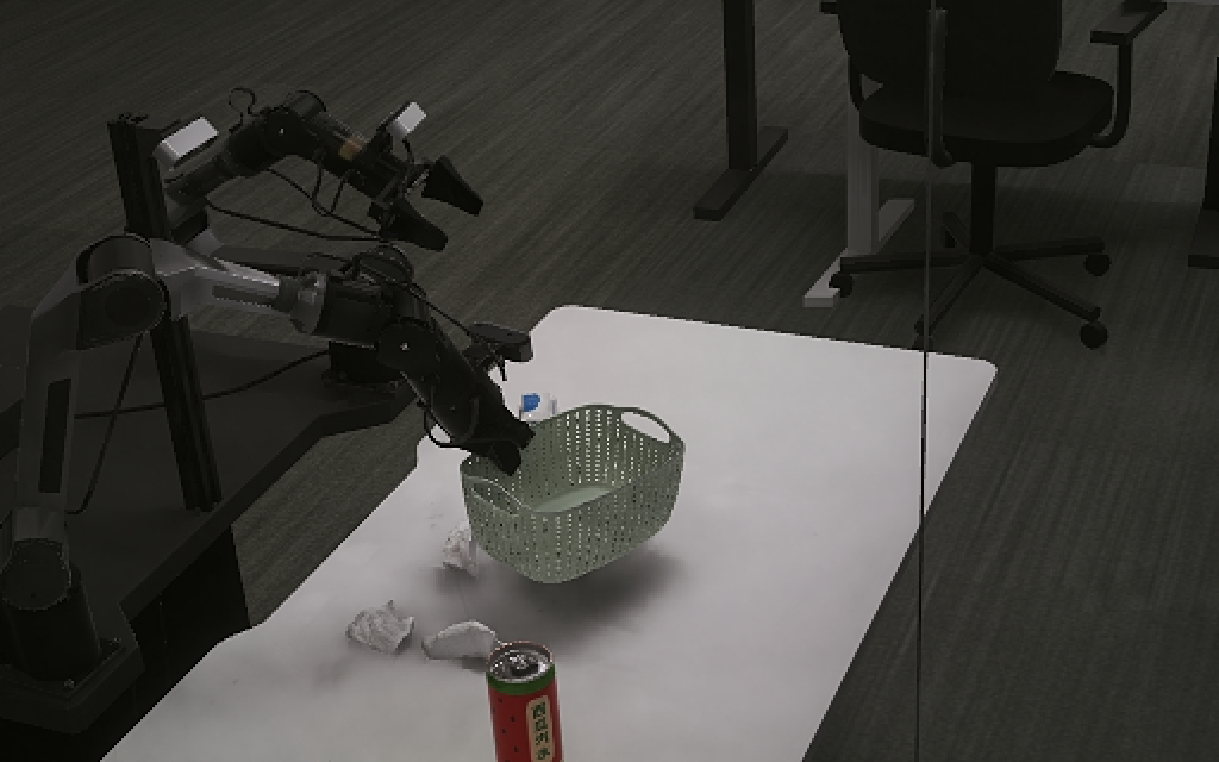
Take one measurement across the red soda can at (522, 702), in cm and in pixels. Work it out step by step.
Real size ≈ 5.5 cm
Edge pixels: (490, 706), (556, 699)
Apparent size = √((556 - 490)² + (706 - 699)²) = 66 px
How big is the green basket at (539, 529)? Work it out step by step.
Real size ≈ 23.0 cm
Edge pixels: (476, 540), (680, 438)
Apparent size = √((680 - 476)² + (540 - 438)²) = 228 px
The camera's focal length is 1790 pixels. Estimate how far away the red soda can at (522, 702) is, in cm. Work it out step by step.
Distance = focal length · real size / apparent size = 1790 · 5.5 / 66 = 149.2 cm
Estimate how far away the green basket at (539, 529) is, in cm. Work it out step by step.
Distance = focal length · real size / apparent size = 1790 · 23.0 / 228 = 180.6 cm
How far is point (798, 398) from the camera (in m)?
2.131
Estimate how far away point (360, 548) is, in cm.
190.3
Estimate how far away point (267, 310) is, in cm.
159.3
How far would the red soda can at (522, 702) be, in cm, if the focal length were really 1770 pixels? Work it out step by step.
Distance = focal length · real size / apparent size = 1770 · 5.5 / 66 = 147.5 cm
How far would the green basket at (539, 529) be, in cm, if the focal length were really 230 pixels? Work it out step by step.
Distance = focal length · real size / apparent size = 230 · 23.0 / 228 = 23.2 cm
